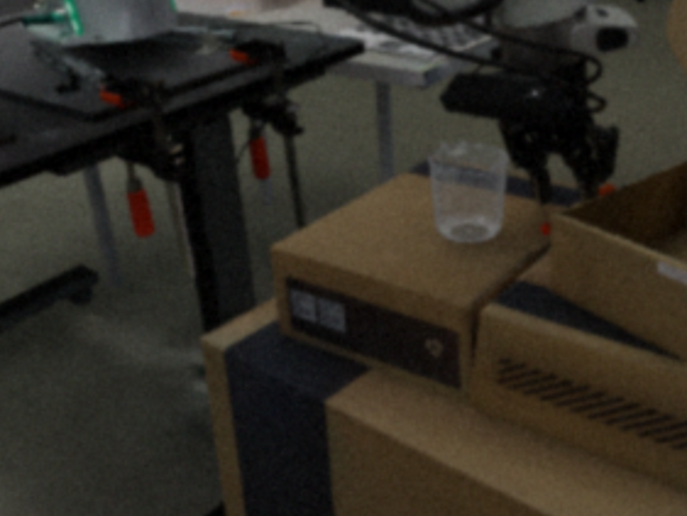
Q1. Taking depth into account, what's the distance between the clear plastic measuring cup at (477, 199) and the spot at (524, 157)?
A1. about 11.0 centimetres

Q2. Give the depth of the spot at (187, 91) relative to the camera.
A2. about 105.2 centimetres

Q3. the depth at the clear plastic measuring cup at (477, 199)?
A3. about 80.8 centimetres

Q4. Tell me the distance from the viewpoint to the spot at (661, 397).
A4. about 63.5 centimetres

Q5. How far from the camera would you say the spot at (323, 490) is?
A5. about 87.1 centimetres

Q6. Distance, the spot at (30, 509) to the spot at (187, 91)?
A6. about 92.0 centimetres

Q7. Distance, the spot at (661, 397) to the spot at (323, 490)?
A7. about 38.1 centimetres

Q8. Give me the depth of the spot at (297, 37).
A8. about 127.4 centimetres

